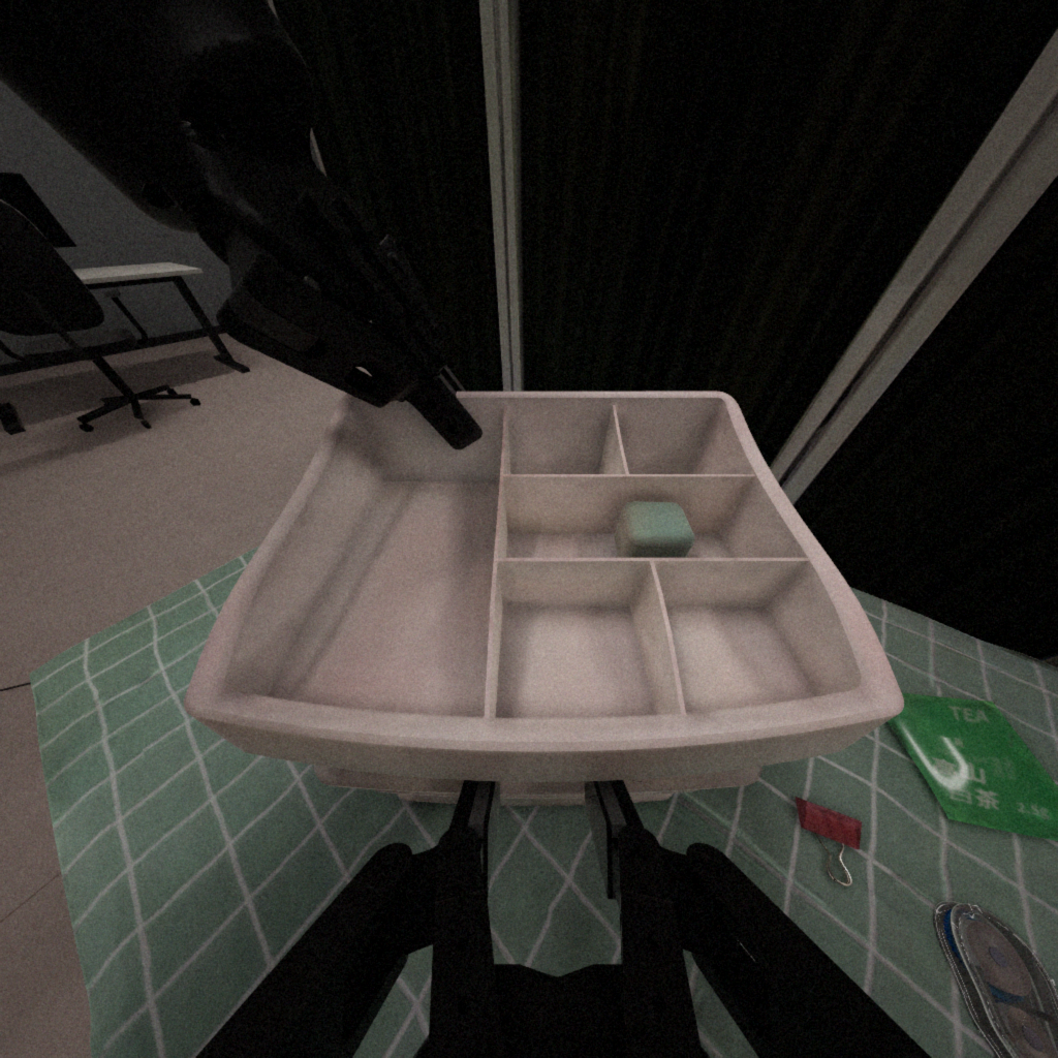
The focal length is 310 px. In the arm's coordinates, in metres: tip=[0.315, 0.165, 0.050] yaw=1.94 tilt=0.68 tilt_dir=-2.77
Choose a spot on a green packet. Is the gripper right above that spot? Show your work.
Green packet: at (1021, 796)
Where the gripper would land: (541, 792)
Offset right in the picture ≈ 0.364 m
Offset up in the picture ≈ 0.005 m
Picture right, in the arm's axes = (cos(yaw), sin(yaw)) = (cos(1.94), sin(1.94)) = (-0.361, 0.933)
Picture up, in the arm's axes = (-sin(yaw), cos(yaw)) = (-0.933, -0.361)
Move = offset right × picture right + offset up × picture up = 0.364 × (-0.361, 0.933) + 0.005 × (-0.933, -0.361) = (-0.136, 0.338) m
Goal = tip + move = (0.315, 0.165) + (-0.136, 0.338) = (0.179, 0.503) m
Distance to move = √((-0.136)² + 0.338²) = 0.364 m
Lined up (within 0.02 m)? 0.364 ≥ 0.02, so no
